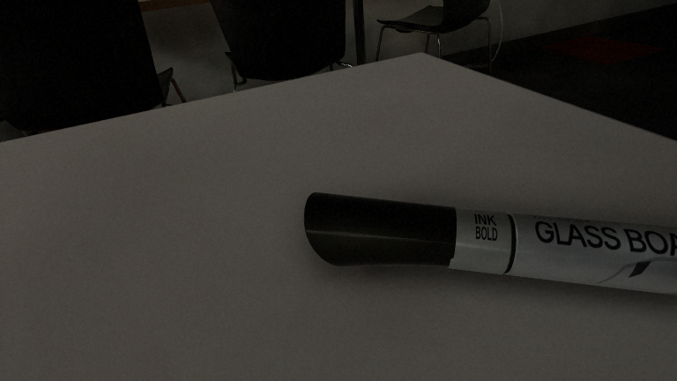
> Estimate the distance between the camera and the chair at 442,22. Use cm.
147.5 cm
> Estimate how far from the lens the marker at 562,253 is. Use cm.
7.5 cm
> Please tell me the depth of point 212,351 as seen from the camera. Use cm.
8.0 cm
